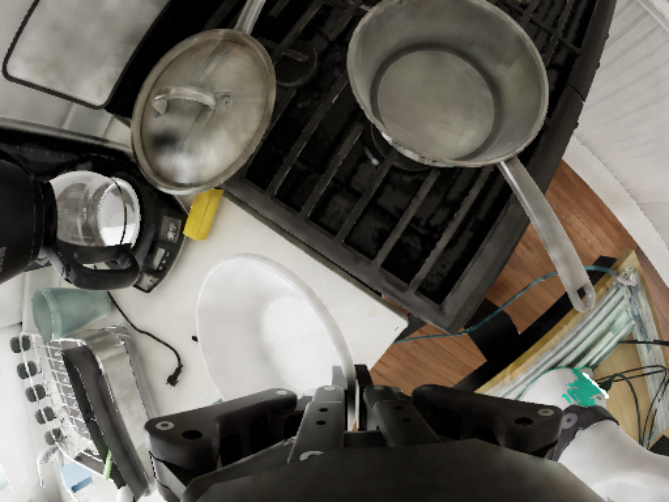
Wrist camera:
Q: In this picture, how far from the camera is the yellow block located at (192,228)?
a) 394 millimeters
b) 600 millimeters
c) 258 millimeters
d) 915 millimeters
A: a) 394 millimeters
Q: depth of the covered steel pot located at (247,13)
a) 545 millimeters
b) 58 millimeters
c) 259 millimeters
d) 123 millimeters
A: c) 259 millimeters
Q: depth from camera for the long dark grey container located at (127,472)
a) 176 millimeters
b) 328 millimeters
A: b) 328 millimeters
Q: Which is nearest the camera out of the pot lid located at (199,97) and the dish rack located at (130,374)?
a) the pot lid
b) the dish rack
A: a) the pot lid
